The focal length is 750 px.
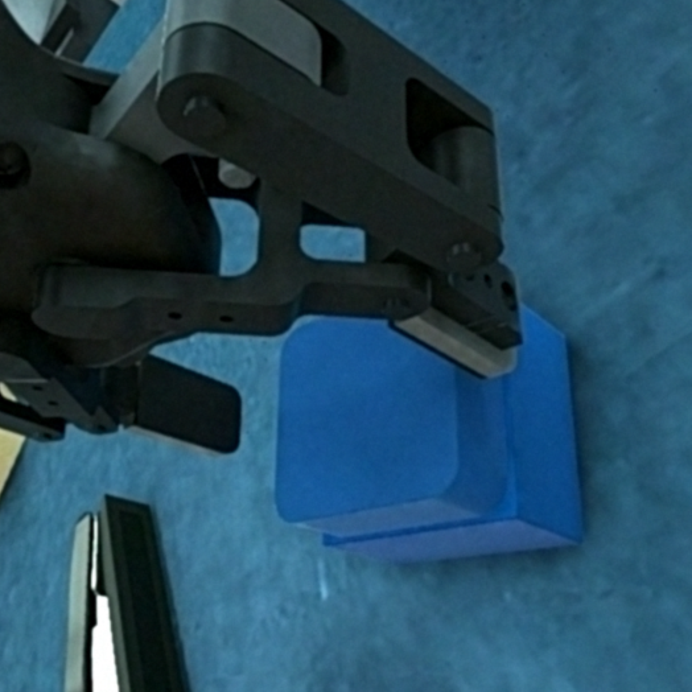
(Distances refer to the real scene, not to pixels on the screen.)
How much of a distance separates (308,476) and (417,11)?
0.23 meters

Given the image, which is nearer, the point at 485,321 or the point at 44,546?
the point at 485,321

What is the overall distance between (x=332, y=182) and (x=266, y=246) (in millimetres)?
28

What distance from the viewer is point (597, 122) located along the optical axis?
265 millimetres

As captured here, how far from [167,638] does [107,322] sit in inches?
8.92

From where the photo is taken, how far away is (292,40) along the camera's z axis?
0.10 metres

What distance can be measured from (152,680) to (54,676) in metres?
0.11

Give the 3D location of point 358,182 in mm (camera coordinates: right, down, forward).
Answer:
(1, -22, 107)

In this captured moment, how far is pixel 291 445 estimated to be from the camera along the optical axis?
216mm

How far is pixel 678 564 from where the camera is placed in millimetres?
197

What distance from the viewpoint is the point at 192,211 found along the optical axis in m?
0.13

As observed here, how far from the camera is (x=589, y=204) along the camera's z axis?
25.5 cm

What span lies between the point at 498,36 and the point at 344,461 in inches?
7.56

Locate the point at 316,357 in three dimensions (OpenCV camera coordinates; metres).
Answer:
(-0.010, 0.004, 0.222)

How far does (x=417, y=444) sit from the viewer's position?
7.34 inches

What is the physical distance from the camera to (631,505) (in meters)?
0.21

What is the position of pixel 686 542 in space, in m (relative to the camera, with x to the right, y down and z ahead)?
(0.086, 0.051, 0.198)

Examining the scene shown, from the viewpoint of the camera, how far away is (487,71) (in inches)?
12.10

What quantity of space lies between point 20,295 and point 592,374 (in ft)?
0.54
